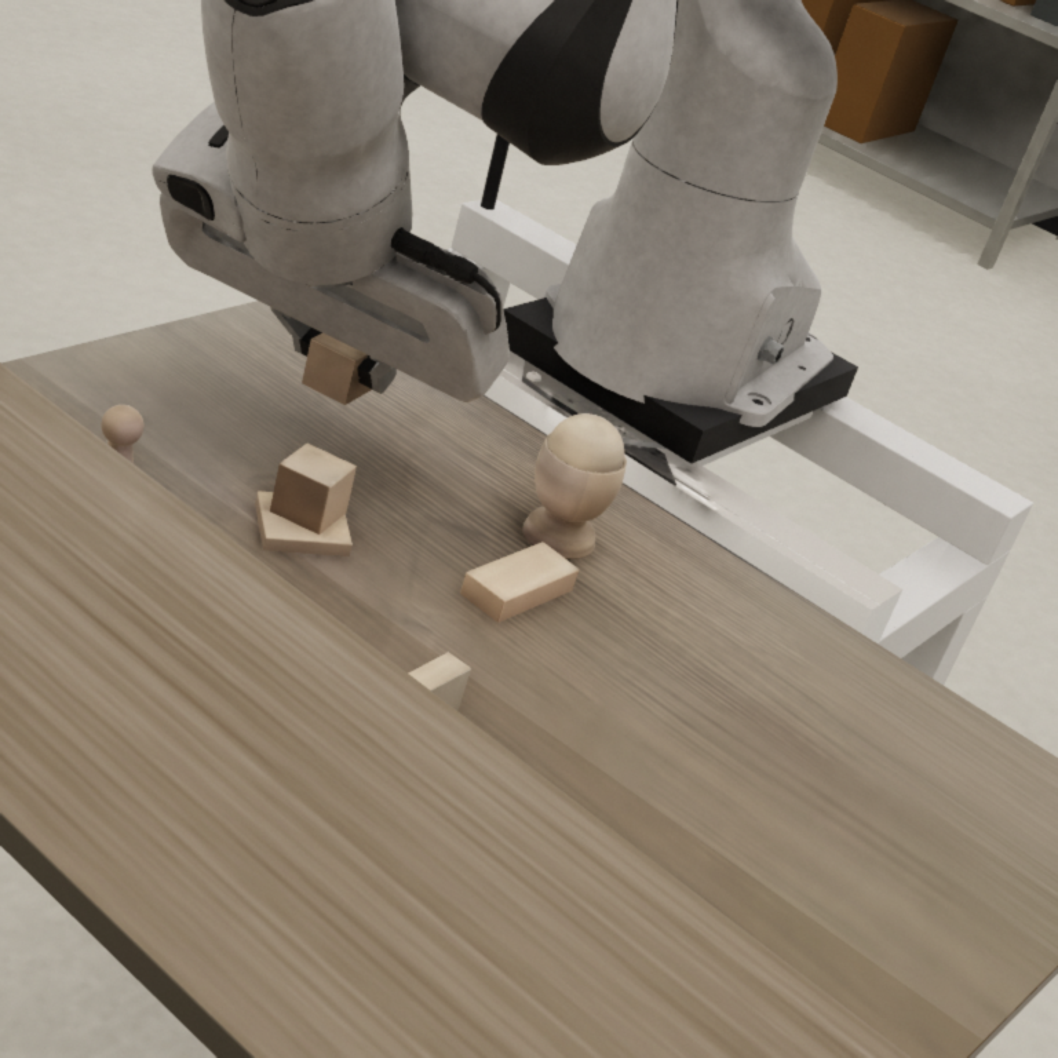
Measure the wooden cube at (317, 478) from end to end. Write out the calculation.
Actual size ≈ 4.1 cm
Opposite edges: (296, 523), (329, 453)
Apparent size = √((329 − 296)² + (523 − 453)²) = 77 px
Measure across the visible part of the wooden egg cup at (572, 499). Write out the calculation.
Actual size ≈ 3.9 cm
Opposite edges: (535, 489), (604, 509)
Apparent size = √((604 − 535)² + (509 − 489)²) = 72 px
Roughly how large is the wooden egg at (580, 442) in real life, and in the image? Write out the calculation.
Actual size ≈ 4.0 cm
Opposite edges: (548, 442), (622, 442)
Apparent size = 622 − 548 = 74 px
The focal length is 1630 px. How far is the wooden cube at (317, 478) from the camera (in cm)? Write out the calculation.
Distance = focal length × actual size ÷ apparent size = 1630 × 4.1 ÷ 77 = 86.8 cm
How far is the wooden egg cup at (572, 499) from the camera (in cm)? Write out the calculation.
Distance = focal length × actual size ÷ apparent size = 1630 × 3.9 ÷ 72 = 88.3 cm
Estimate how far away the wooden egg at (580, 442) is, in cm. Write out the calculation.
Distance = focal length × actual size ÷ apparent size = 1630 × 4.0 ÷ 74 = 88.1 cm
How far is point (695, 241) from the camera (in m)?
0.995
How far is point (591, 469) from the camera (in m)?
0.871
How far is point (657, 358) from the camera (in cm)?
102.8
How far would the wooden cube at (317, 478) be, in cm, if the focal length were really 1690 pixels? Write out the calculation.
Distance = focal length × actual size ÷ apparent size = 1690 × 4.1 ÷ 77 = 90.0 cm
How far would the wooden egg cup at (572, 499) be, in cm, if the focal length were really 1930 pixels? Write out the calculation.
Distance = focal length × actual size ÷ apparent size = 1930 × 3.9 ÷ 72 = 104.5 cm
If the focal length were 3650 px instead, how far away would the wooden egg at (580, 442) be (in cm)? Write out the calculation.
Distance = focal length × actual size ÷ apparent size = 3650 × 4.0 ÷ 74 = 197.3 cm
